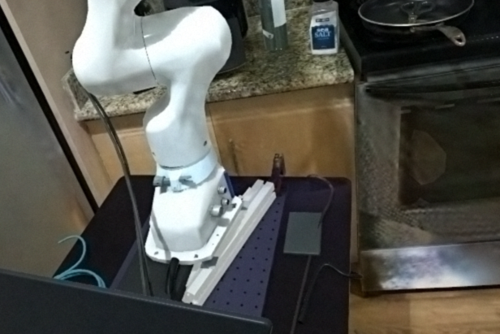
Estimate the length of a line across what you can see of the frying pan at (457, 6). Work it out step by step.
Physical span ≈ 27.0 cm
Edge pixels: (362, 4), (464, 18)
Span in the image = √((464 - 362)² + (18 - 4)²) = 103 px
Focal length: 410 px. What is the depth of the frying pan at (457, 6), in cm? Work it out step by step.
Distance from the camera = focal length · physical span / span in the image = 410 · 27.0 / 103 = 107.5 cm
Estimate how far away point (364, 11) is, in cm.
117.8
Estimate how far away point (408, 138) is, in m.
1.136
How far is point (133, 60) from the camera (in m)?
0.615
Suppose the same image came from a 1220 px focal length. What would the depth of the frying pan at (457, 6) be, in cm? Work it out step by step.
Distance from the camera = focal length · physical span / span in the image = 1220 · 27.0 / 103 = 319.8 cm
